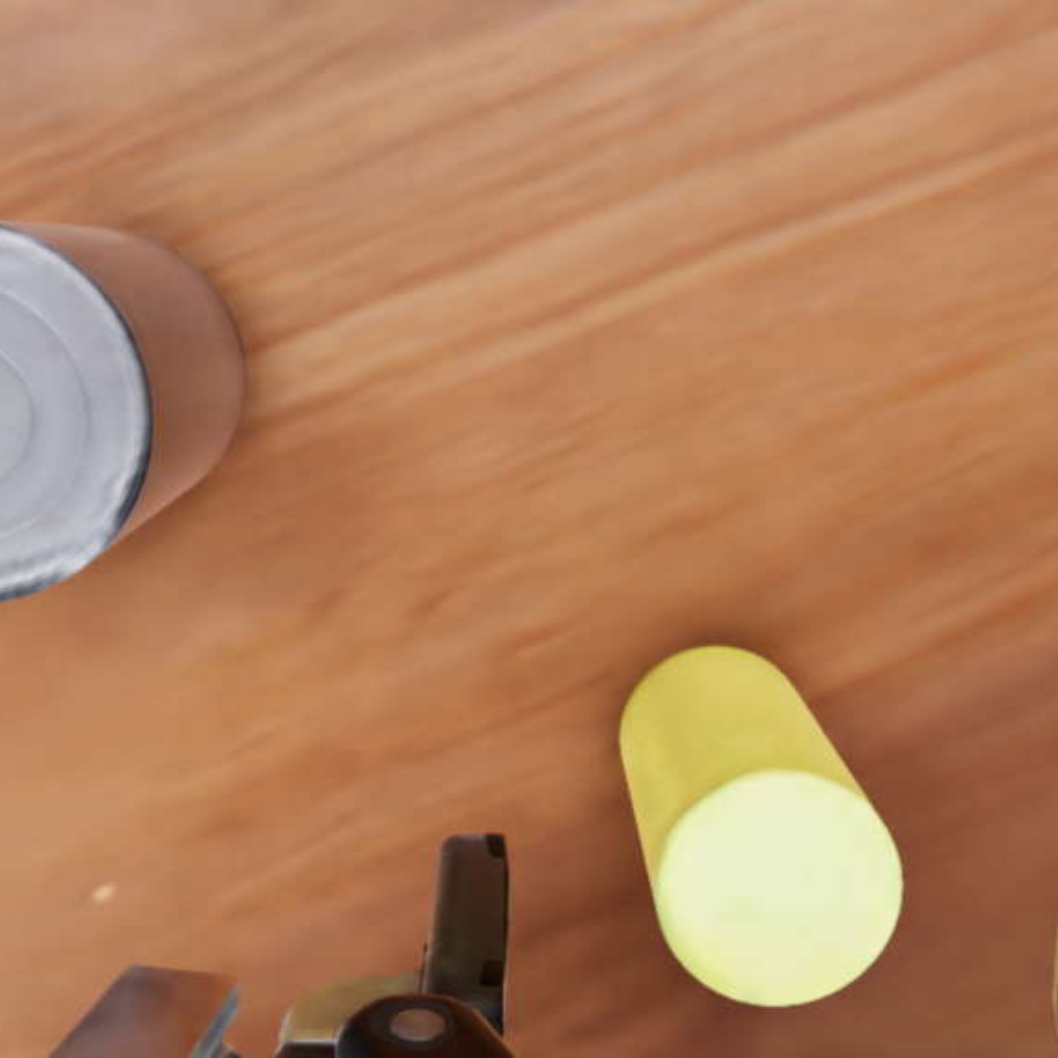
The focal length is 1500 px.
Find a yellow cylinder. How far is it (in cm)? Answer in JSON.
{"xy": [763, 906], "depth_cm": 17.9}
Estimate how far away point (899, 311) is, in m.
0.227
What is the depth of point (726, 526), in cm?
23.2
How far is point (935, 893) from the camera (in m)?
0.244
